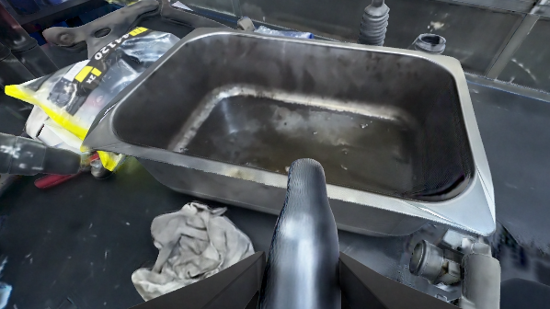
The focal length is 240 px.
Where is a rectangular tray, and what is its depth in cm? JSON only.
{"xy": [436, 162], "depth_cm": 36.2}
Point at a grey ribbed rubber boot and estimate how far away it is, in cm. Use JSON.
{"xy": [373, 17], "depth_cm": 43.7}
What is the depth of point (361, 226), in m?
0.33
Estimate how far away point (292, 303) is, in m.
0.07
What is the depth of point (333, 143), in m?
0.47
